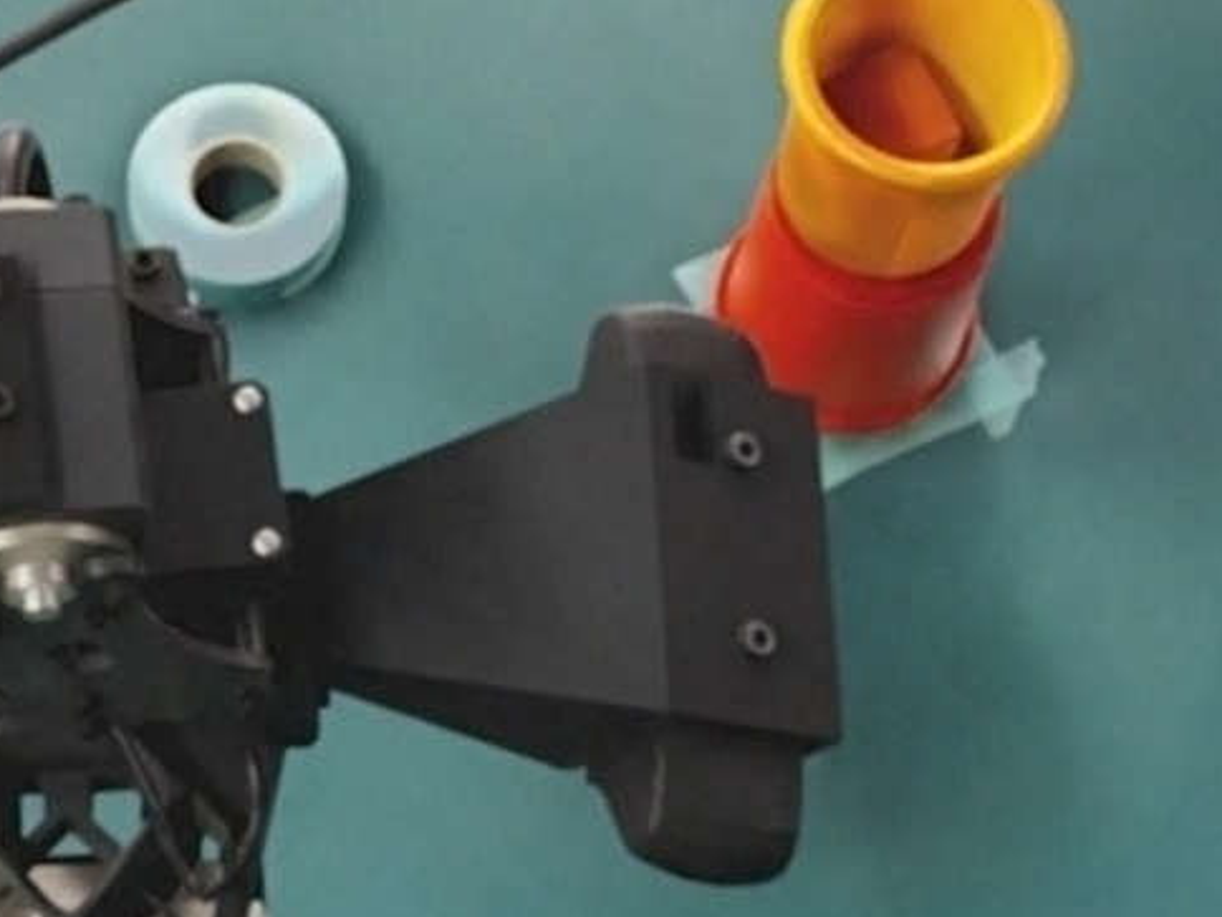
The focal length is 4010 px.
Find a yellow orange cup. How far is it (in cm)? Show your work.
Pixel: (985, 79)
Endpoints: (792, 99), (1060, 111)
Span in pixels = sqrt((1060 - 792)^2 + (111 - 99)^2) = 268 px
Actual span ≈ 5.5 cm
Distance from the camera = focal length * actual span / span in pixels = 4010 * 5.5 / 268 = 82.3 cm
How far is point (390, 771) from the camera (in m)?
0.934
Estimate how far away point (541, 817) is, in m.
0.930
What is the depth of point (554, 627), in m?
0.592
